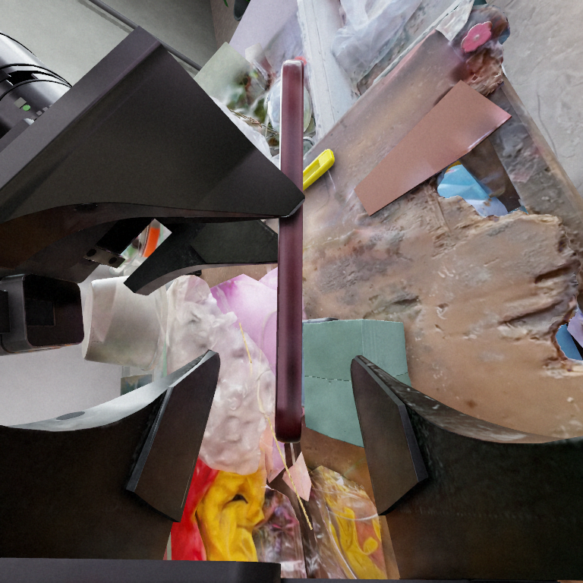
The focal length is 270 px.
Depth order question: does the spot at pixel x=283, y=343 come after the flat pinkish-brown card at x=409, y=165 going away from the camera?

no

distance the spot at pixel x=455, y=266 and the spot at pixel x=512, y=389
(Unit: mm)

115 mm

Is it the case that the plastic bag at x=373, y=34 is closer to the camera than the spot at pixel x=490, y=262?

no

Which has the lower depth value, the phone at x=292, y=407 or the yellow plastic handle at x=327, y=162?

the phone

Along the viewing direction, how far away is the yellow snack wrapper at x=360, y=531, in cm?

30.7 cm

